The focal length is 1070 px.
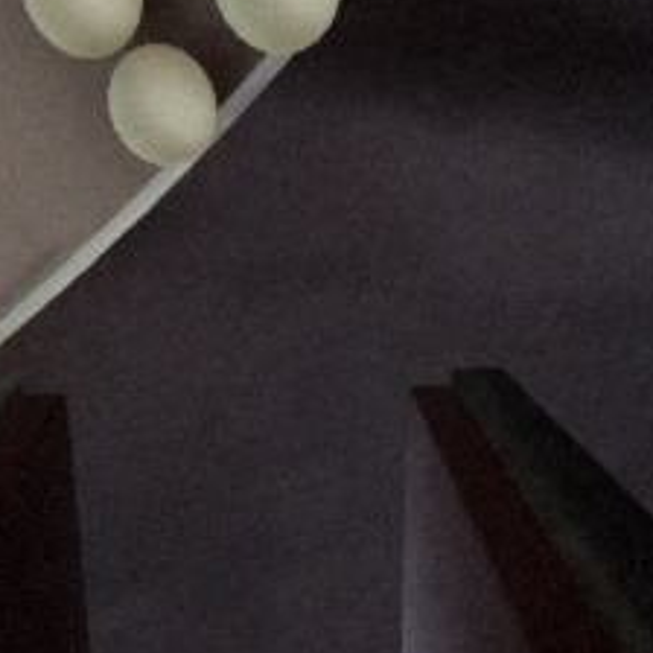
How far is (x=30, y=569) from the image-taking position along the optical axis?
0.184 ft

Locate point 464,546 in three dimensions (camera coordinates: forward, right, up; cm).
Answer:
(5.0, 0.7, -1.1)

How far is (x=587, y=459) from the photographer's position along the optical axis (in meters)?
0.05

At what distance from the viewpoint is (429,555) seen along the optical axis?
6.1 centimetres

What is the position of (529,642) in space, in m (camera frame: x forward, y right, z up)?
(0.038, 0.007, -0.011)

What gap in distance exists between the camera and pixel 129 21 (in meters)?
0.11

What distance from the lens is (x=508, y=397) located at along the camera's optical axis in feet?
0.21

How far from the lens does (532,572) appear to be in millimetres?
43

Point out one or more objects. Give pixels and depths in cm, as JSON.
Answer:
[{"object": "cream rounded ball", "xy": [164, 129], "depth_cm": 11.5}]

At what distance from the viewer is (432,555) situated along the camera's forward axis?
0.06 m

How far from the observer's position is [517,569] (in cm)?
4.3
